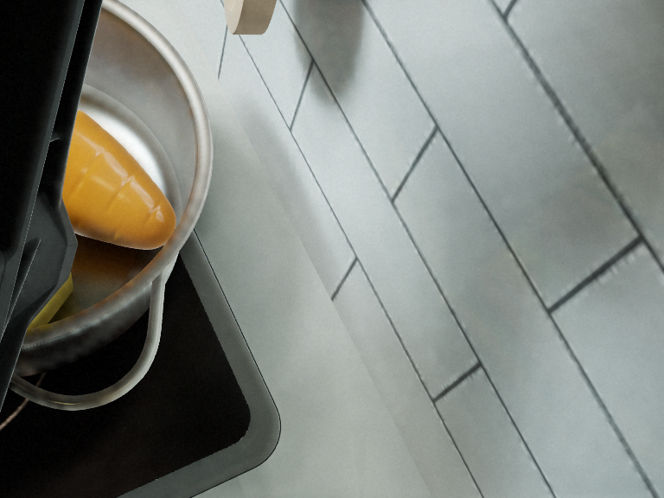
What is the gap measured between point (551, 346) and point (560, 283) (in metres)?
0.018

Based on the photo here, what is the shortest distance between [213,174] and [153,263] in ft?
0.281

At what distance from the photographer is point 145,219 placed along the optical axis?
0.833 ft

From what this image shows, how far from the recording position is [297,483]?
0.257 metres

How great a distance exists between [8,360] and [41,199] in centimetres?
3.5

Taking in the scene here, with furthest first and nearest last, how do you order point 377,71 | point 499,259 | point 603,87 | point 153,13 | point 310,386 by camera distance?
1. point 153,13
2. point 310,386
3. point 377,71
4. point 499,259
5. point 603,87

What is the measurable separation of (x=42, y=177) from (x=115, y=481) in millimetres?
115

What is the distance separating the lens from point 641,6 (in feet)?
0.412

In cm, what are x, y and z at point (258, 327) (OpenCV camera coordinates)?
(-2.5, 2.6, 27.6)

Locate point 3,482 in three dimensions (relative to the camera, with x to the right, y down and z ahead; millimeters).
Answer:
(-94, 67, 236)

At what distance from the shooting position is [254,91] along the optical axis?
28.6 centimetres

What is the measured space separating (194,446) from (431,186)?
0.373 ft

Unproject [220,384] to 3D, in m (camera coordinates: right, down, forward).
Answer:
(-0.035, 0.043, 0.262)

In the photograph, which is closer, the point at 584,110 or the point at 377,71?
the point at 584,110

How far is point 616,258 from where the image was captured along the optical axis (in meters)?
0.149

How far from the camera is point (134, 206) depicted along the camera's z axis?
0.826ft

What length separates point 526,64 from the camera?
6.07 inches

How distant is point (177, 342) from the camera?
265mm

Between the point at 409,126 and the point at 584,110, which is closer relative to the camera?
the point at 584,110

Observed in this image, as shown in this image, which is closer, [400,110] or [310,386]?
[400,110]

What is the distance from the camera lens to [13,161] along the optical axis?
0.124 metres

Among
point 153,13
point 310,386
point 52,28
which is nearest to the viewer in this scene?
point 52,28

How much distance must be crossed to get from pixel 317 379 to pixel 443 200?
0.099 m
